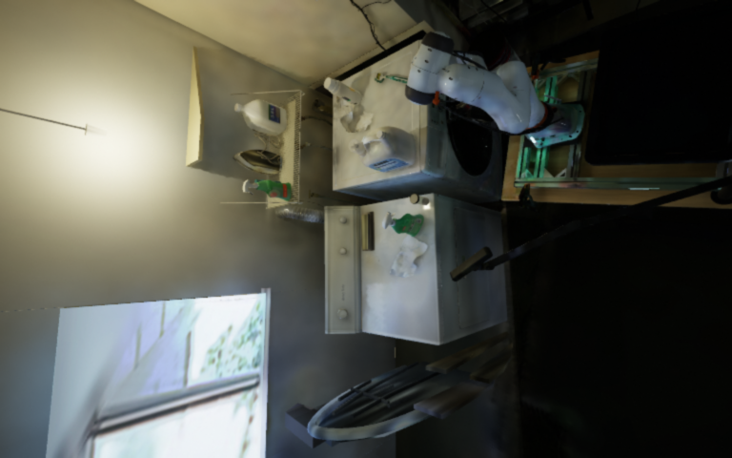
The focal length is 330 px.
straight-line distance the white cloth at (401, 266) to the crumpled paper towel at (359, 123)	0.85 meters
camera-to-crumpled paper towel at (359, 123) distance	1.88 meters
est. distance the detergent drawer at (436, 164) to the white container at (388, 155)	0.27 meters
